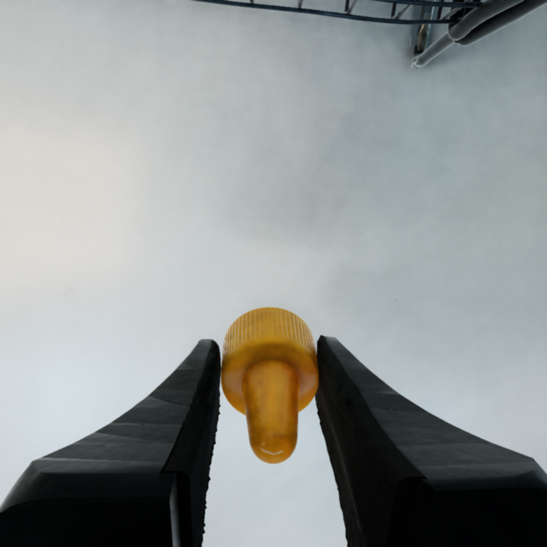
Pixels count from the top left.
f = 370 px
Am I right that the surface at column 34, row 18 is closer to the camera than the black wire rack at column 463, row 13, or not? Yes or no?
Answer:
No.
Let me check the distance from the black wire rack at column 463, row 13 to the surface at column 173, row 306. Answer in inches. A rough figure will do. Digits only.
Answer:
6
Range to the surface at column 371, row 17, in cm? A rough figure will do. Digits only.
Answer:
10
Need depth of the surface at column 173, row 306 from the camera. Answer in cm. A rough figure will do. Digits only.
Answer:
18
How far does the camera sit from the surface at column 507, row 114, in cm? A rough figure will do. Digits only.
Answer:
15
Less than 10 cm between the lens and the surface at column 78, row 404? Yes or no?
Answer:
No.
